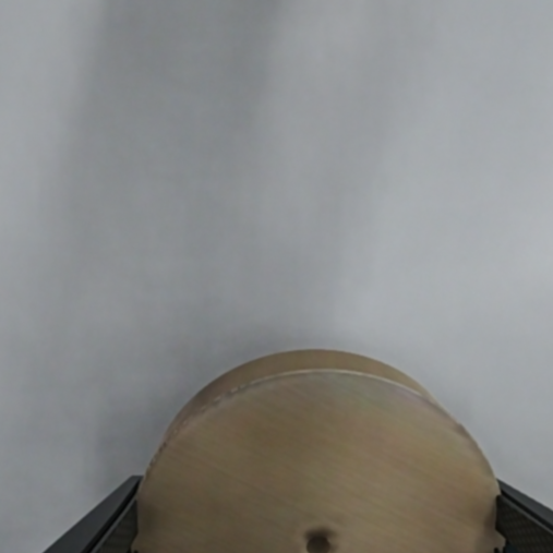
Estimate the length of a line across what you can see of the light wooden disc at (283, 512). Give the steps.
Real size ~ 8.5 cm
Endpoints: (137, 512), (496, 512)
Size in the image = 496 - 137 = 359 px
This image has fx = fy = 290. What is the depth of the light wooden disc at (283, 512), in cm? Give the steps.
Distance = focal length * real size / size in the image = 290 * 8.5 / 359 = 6.9 cm
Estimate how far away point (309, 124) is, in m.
0.104
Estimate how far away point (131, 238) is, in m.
0.108
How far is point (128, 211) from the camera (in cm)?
10.8
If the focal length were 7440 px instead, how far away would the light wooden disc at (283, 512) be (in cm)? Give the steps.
Distance = focal length * real size / size in the image = 7440 * 8.5 / 359 = 176.2 cm
